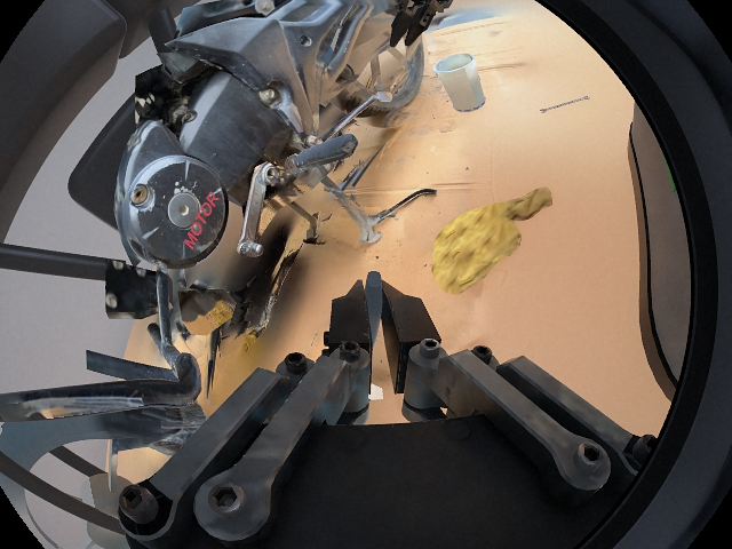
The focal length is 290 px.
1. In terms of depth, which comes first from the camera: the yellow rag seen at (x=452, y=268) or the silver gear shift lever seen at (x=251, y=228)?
The silver gear shift lever.
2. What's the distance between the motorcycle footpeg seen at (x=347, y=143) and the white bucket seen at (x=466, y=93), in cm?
Approx. 55.4 centimeters.
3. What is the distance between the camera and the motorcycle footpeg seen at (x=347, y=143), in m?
Approx. 0.318 meters.
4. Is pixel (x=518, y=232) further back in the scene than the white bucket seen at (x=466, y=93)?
No.
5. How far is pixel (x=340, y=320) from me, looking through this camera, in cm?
Approx. 8.7 centimeters.
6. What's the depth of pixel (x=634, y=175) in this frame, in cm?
Approx. 32.5 centimeters.
